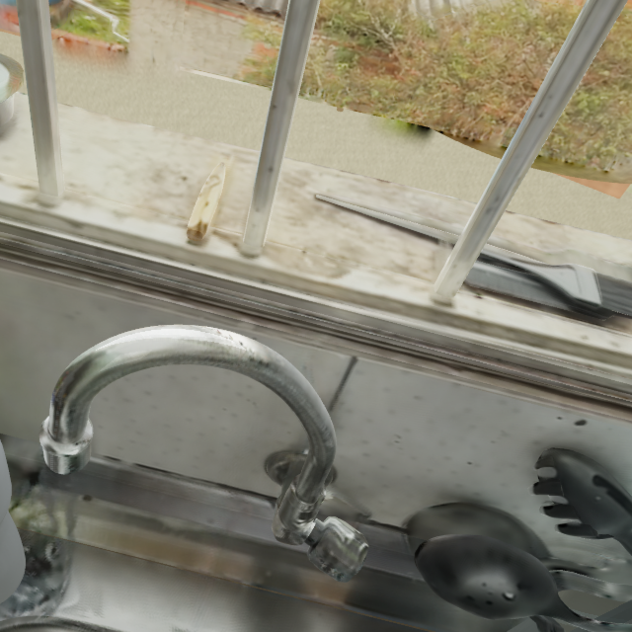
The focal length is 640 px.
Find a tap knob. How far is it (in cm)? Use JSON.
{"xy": [344, 557], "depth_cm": 42.0}
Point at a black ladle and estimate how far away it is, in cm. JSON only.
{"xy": [475, 573], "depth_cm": 40.0}
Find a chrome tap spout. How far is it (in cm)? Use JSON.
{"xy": [212, 350], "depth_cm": 24.6}
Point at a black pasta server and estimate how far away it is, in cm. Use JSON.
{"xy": [615, 519], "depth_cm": 38.8}
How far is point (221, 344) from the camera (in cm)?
24.8
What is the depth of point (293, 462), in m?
0.448
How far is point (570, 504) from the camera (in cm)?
39.3
